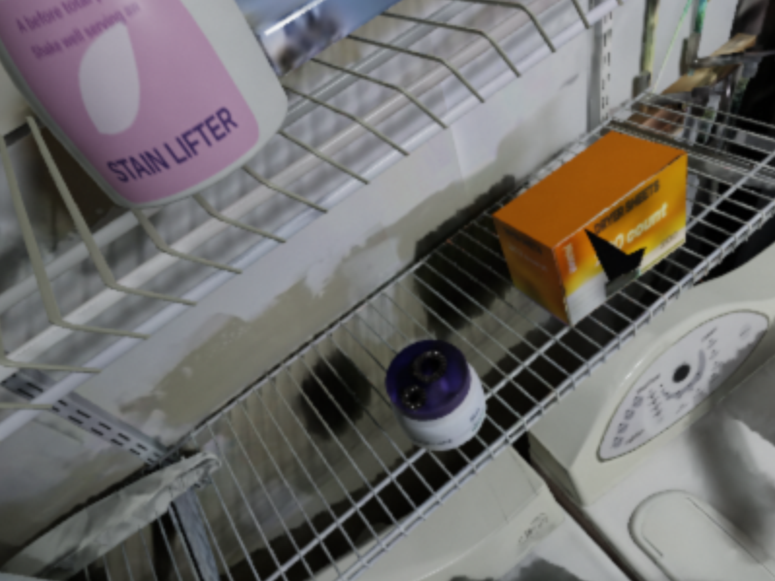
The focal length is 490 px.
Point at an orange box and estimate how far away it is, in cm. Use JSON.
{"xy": [624, 177], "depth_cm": 51.7}
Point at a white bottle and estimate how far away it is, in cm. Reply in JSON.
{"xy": [168, 67], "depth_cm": 18.6}
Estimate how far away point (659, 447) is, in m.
0.78
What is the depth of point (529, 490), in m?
0.73
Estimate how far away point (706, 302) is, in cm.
74.7
